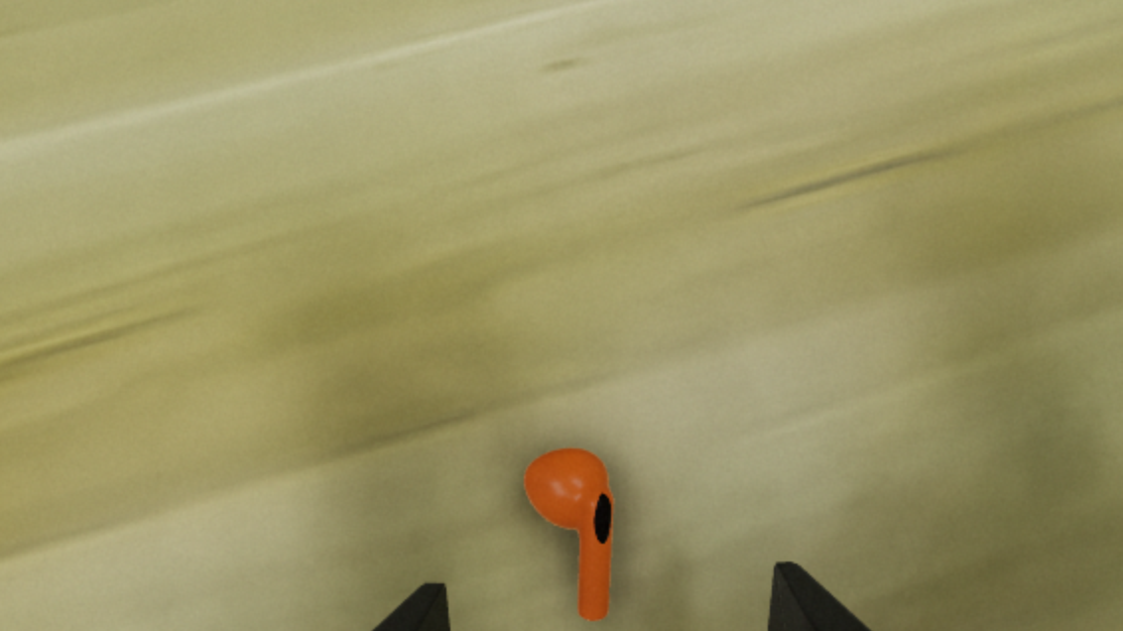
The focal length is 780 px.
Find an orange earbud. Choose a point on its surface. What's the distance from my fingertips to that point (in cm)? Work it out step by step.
Where the fingertips would meet: at (610, 607), depth ≈ 10.8 cm
Orange earbud: at (556, 487), depth ≈ 15.2 cm
Forward = object depth − fingertip depth = 15.2 − 10.8 = 4.4 cm
Right of the fingertips ≈ -1.2 cm
Down from the fingertips ≈ -0.5 cm
Straight-line distance = √(forward² + right² + down²) = √(4.4² + (-1.2)² + (-0.5)²) = 4.6 cm
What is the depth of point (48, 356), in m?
0.17
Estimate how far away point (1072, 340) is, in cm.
17.7
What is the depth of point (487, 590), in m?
0.16
